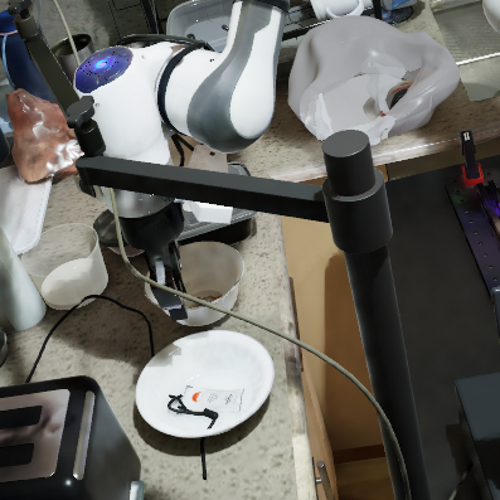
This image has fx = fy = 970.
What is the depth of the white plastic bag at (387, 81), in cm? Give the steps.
Real span ≈ 29.2 cm
Opposite edges: (289, 76), (457, 85)
Apparent span = √((457 − 289)² + (85 − 76)²) = 168 px
Depth = focal length × real span / apparent span = 970 × 29.2 / 168 = 168.6 cm
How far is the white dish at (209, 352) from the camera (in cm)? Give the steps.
Real span ≈ 17.9 cm
Opposite edges: (142, 415), (268, 352)
Apparent span = √((268 − 142)² + (415 − 352)²) = 141 px
Depth = focal length × real span / apparent span = 970 × 17.9 / 141 = 123.1 cm
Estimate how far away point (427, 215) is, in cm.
142.3
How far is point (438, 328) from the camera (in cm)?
125.2
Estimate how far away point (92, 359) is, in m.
1.394
